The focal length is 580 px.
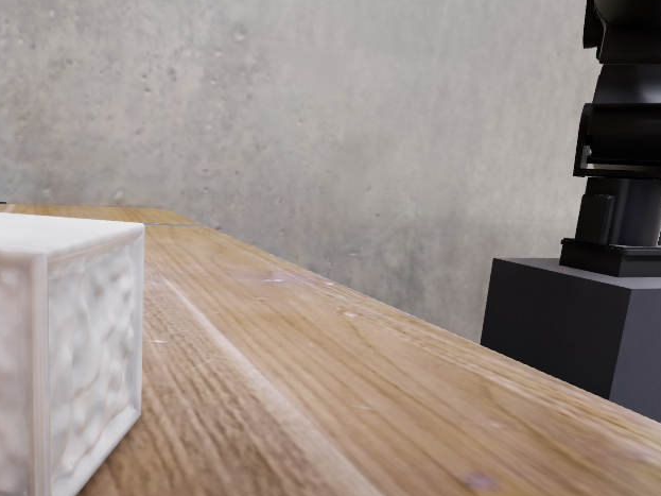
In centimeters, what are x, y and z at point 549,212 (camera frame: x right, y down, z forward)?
(40.7, -6.1, 120.5)

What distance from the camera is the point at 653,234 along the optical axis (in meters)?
0.529

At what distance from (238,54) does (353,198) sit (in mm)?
297

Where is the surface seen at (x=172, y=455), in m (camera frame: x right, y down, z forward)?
(-0.038, 0.050, 0.132)

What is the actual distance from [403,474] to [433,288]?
98.2cm

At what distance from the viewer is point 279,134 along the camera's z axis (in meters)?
0.929

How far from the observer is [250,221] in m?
0.924

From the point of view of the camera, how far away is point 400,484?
0.434 ft

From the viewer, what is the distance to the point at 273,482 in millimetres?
126

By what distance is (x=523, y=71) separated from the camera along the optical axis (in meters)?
1.130

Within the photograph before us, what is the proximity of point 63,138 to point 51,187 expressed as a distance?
7.0cm

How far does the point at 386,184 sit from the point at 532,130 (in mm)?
316

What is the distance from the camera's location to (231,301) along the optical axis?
0.297 meters

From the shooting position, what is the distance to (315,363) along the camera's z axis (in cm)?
21.1

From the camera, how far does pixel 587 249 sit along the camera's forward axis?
1.782 ft

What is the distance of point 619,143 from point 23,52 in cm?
70.3

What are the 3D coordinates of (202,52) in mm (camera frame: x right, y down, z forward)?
(-195, -284, 858)
